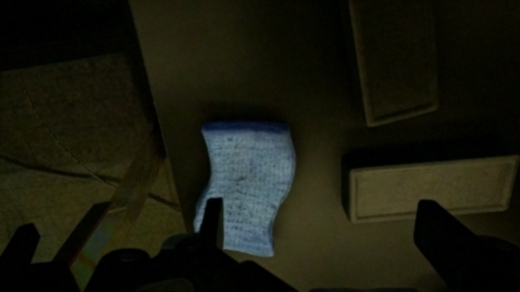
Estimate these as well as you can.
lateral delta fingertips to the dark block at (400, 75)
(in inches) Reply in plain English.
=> The side-to-side move that centers the gripper on the dark block at (400, 75) is 2.6 inches to the right.
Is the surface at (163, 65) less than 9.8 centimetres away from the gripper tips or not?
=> Nope.
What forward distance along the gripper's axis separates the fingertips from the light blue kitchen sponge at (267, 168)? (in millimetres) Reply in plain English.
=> Along the tool axis, the light blue kitchen sponge at (267, 168) sits beyond the tool tip by 96 millimetres.
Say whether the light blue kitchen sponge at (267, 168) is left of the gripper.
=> Yep.
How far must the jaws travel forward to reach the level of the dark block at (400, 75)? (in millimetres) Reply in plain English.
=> Projected onto the approach axis, the distance from the fingertips to the dark block at (400, 75) comes to 76 millimetres.
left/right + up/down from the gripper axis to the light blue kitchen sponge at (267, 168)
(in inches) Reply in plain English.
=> In the tool frame, pointing the fingers straight at the light blue kitchen sponge at (267, 168) calls for a shift of 0.7 inches to the left and 0.6 inches down.
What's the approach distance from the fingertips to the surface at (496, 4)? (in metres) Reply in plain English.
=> The axial distance from the jaws to the surface at (496, 4) is 0.095 metres.
